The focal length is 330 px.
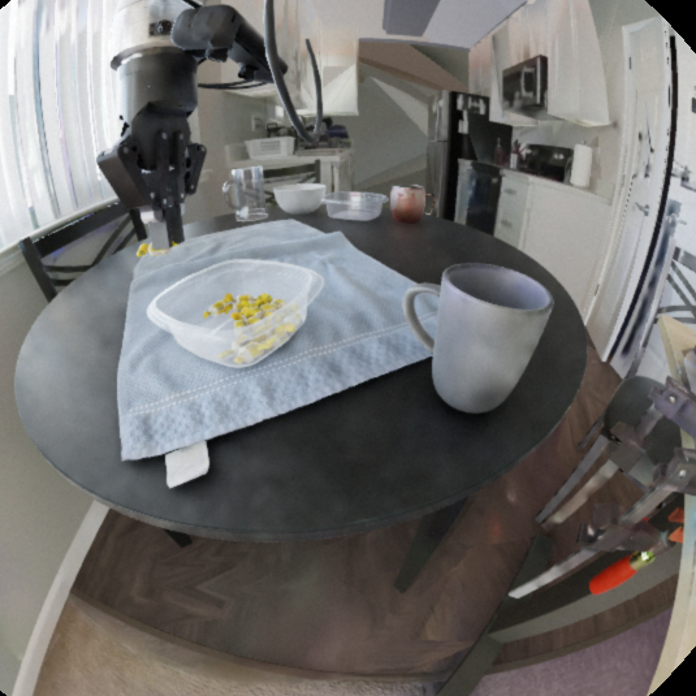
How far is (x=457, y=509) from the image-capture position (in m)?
0.390

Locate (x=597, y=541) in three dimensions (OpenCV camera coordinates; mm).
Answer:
(220, 165, 188)

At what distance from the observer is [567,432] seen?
115.4cm

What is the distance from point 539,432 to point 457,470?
3.58 inches

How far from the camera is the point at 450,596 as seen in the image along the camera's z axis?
0.681 meters

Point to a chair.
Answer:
(98, 220)

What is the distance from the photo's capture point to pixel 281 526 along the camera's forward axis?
0.181 metres

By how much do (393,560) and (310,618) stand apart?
0.287m

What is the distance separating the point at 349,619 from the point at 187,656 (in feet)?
1.458

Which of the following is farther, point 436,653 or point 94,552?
point 94,552

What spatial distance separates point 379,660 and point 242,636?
0.352 meters

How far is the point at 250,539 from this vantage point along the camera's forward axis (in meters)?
0.182

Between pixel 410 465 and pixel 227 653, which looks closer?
pixel 410 465

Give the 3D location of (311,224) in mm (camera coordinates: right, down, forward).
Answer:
(-91, -317, 789)

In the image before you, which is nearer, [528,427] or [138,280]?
[528,427]

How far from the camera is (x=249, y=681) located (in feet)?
1.532

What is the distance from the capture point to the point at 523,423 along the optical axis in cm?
25.2

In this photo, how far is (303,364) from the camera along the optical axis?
309 millimetres

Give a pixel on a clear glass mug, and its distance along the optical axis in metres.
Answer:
(250,204), 0.824 metres

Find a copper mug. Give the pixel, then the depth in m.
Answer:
(409, 203), 0.759 m

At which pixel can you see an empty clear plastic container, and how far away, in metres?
(374,204), 0.768 metres
